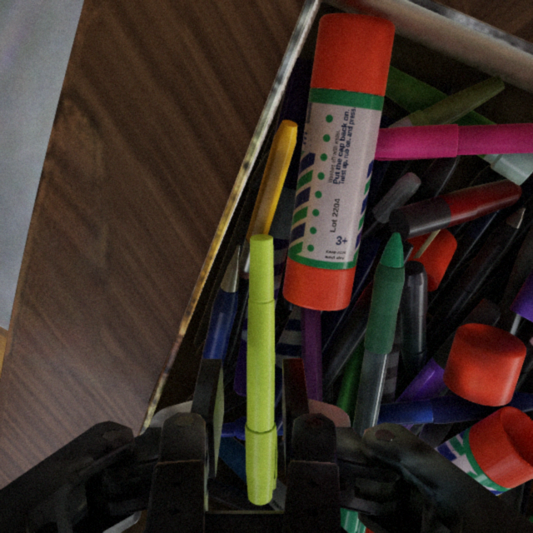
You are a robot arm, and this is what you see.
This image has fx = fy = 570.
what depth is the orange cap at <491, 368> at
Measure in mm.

208 millimetres

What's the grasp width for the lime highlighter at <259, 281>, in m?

0.010 metres

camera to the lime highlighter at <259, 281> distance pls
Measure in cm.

20.6 centimetres

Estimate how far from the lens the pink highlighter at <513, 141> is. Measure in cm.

20.4 centimetres

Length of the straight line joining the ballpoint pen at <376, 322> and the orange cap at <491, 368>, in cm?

4.4 centimetres

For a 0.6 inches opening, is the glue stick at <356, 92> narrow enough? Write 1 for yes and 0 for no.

0

